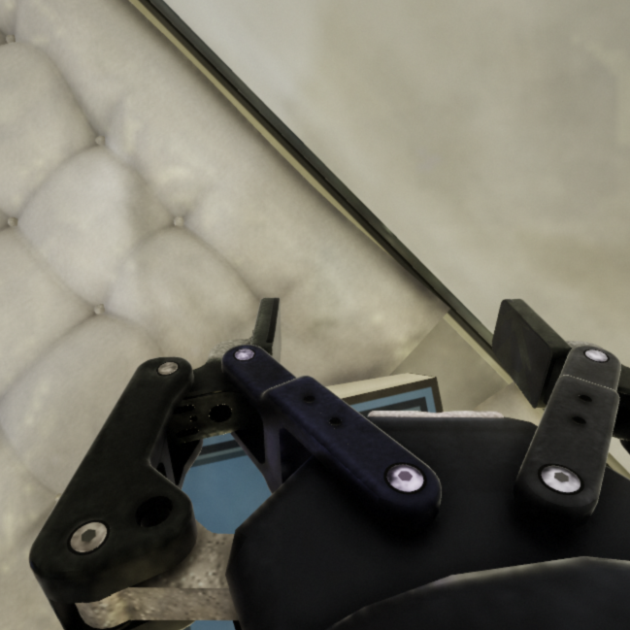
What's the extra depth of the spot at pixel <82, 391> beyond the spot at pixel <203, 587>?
6.0 in
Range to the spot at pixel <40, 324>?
9.0 in
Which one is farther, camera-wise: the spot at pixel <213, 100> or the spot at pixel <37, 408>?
The spot at pixel <213, 100>
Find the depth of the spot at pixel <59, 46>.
9.8 in
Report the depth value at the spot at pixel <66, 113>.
9.8 in
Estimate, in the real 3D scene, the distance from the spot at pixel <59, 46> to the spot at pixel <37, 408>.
7.9 in
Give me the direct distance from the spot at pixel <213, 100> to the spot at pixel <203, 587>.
10.2 in
